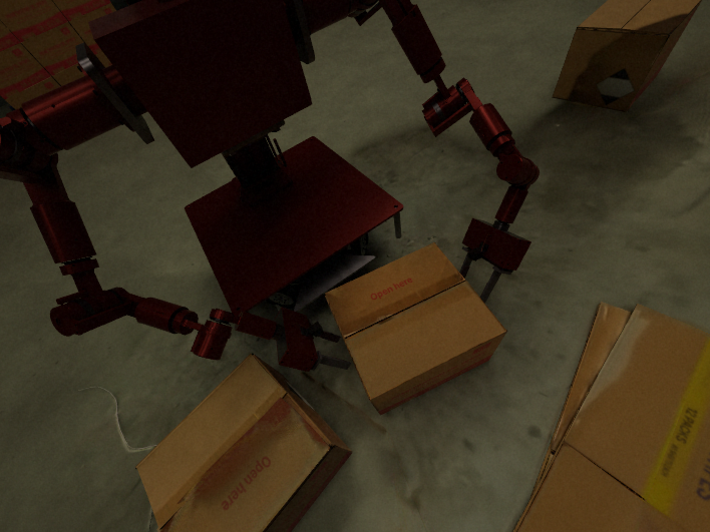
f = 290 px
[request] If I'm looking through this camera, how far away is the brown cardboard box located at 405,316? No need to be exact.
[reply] ~0.7 m
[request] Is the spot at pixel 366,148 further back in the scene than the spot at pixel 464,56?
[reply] no
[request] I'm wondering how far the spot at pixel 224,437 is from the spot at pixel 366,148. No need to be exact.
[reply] ~1.3 m
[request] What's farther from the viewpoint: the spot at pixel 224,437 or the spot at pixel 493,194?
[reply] the spot at pixel 493,194
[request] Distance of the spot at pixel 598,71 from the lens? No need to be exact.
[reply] ~1.3 m
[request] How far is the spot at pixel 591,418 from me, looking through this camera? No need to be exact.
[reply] ~0.7 m
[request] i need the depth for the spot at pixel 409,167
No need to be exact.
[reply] ~1.4 m
